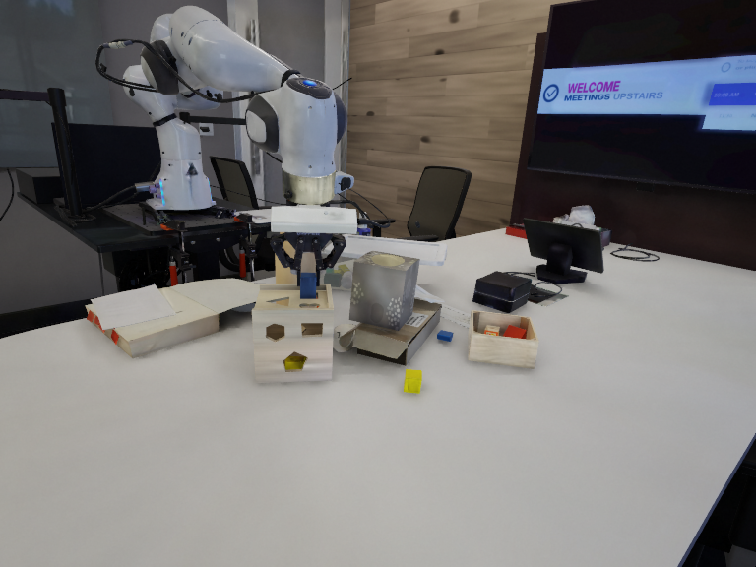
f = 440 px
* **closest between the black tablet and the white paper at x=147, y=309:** The white paper
